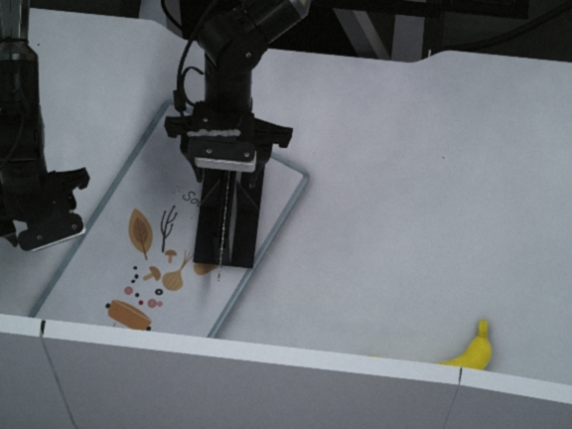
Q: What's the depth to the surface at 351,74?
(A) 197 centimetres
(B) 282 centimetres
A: B
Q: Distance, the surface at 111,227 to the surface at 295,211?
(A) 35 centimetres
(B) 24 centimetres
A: B
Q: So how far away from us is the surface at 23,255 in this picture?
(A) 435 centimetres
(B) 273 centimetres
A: B
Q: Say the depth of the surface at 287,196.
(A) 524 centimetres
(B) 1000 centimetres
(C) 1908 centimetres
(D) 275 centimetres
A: D
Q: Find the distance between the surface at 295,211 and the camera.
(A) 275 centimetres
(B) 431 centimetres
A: A
